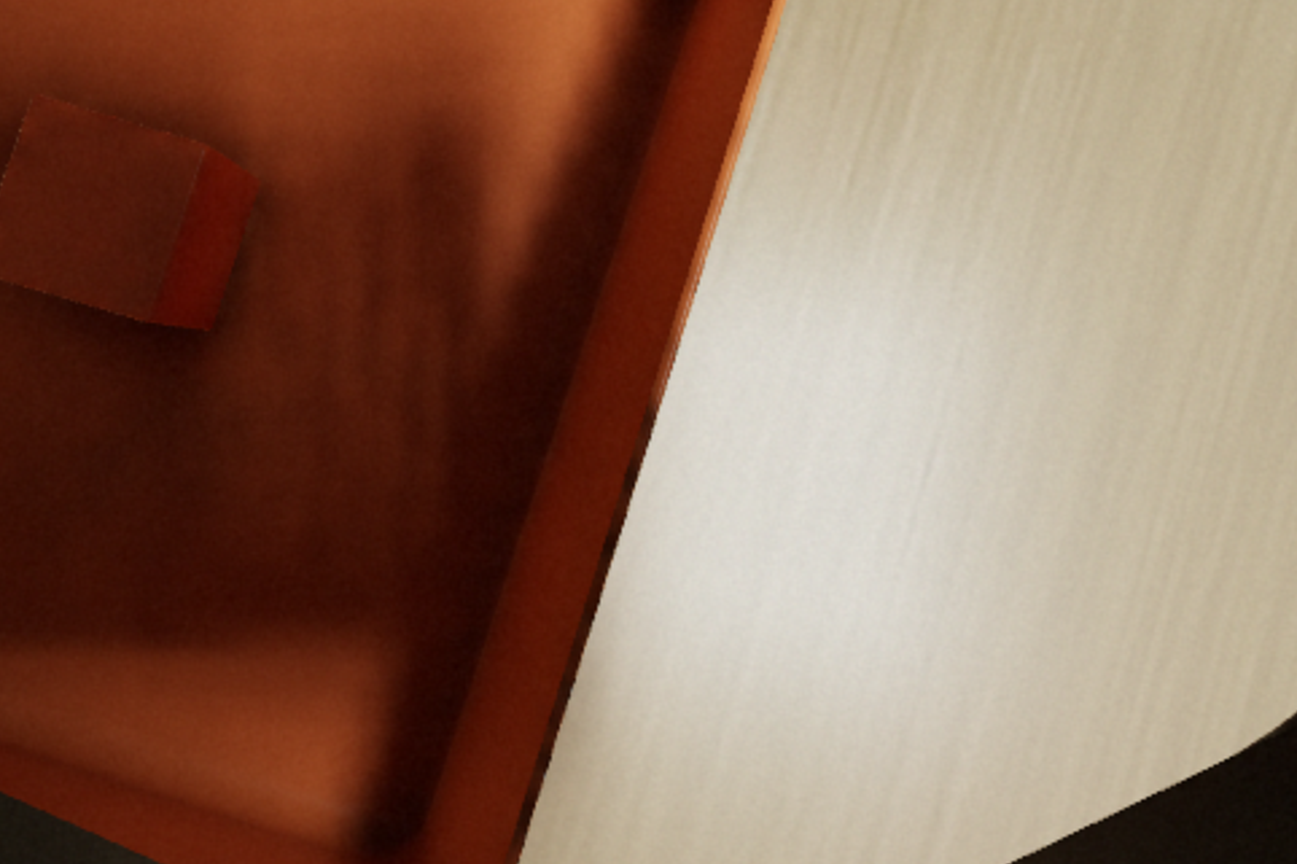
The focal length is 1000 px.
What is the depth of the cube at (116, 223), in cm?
16.0
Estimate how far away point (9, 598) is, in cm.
18.2
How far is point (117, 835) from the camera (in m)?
0.16
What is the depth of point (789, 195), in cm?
19.7
